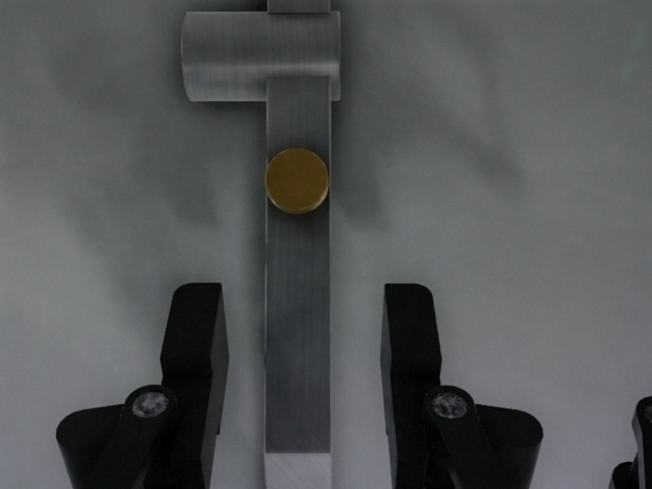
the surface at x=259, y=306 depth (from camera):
6 inches.
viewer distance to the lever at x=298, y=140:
6 inches.
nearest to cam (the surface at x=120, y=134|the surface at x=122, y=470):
The surface at x=122, y=470.
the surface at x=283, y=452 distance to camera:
5 inches.
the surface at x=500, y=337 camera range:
6 inches.
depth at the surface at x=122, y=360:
6 inches.
